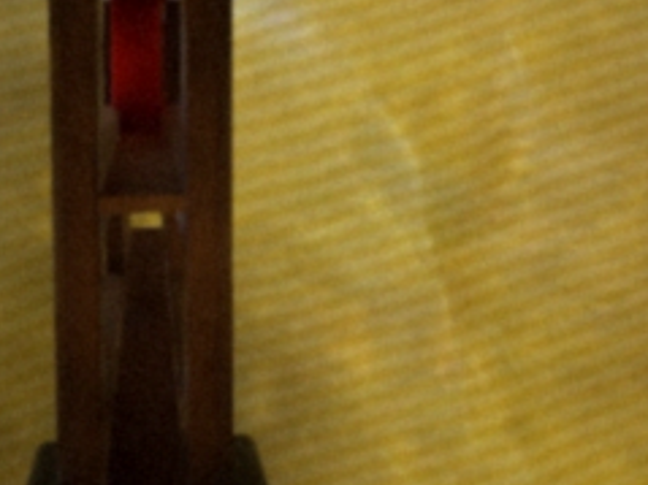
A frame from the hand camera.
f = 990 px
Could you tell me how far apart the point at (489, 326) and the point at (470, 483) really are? approximately 6.1 cm
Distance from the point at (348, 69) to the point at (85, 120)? approximately 29.4 cm
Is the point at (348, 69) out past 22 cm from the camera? yep
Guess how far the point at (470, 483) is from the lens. approximately 41.2 cm
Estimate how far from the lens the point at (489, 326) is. approximately 41.3 cm
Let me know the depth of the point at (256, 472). approximately 11.6 cm
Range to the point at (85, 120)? approximately 10.0 cm
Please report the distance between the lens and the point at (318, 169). approximately 39.2 cm
